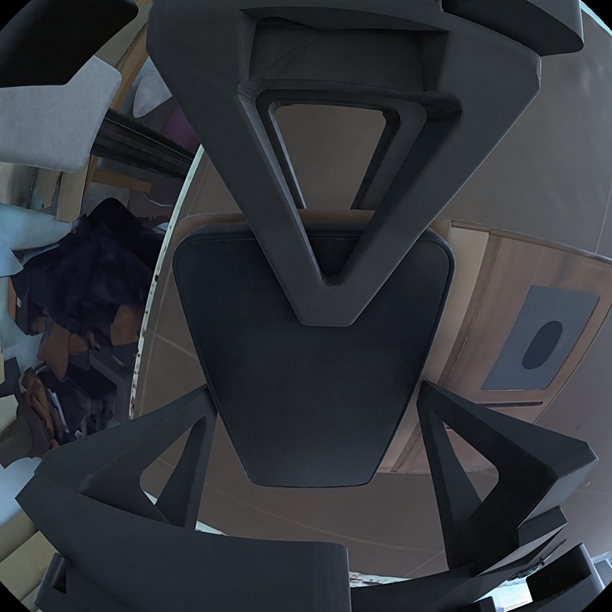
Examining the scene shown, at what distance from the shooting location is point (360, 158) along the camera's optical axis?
11.39 inches

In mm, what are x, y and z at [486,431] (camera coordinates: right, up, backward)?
(50, -34, -62)

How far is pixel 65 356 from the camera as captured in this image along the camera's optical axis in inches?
34.28

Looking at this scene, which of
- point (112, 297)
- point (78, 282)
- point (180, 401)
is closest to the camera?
point (180, 401)

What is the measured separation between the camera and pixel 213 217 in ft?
0.244

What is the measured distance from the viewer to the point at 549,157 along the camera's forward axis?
9.79 inches

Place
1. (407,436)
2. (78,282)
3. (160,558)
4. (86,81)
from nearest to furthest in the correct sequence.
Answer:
(160,558) < (407,436) < (86,81) < (78,282)

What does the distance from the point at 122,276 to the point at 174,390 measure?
74.0 centimetres

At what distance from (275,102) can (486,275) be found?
0.280 feet

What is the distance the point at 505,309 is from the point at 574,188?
1.283 feet

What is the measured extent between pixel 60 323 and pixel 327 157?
3.456 feet

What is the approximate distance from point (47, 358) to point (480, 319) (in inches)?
56.84

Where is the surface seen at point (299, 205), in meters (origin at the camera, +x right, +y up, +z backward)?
(-0.002, 0.028, -0.077)

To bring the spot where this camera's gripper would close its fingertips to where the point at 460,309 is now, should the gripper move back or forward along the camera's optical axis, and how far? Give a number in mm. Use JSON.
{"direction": "back", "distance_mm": 25}

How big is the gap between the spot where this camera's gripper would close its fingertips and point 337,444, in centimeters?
3.1

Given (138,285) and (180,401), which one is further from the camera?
(138,285)

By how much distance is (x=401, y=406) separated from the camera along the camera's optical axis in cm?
10.6

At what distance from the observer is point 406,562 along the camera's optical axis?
0.429 metres

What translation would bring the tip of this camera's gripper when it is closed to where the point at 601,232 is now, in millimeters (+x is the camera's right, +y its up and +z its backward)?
(450, 152, -139)

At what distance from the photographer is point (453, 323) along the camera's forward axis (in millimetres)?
94

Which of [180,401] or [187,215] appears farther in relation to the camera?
[187,215]

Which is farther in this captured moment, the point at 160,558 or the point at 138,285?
the point at 138,285

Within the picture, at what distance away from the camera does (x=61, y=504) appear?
0.031 metres

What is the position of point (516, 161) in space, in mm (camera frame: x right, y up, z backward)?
(270, 185, -261)

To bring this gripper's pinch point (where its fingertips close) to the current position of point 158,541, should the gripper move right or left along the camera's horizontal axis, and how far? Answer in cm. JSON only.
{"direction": "left", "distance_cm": 3.0}

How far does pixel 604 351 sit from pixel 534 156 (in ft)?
1.144

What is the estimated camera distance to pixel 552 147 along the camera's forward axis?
24.4 centimetres
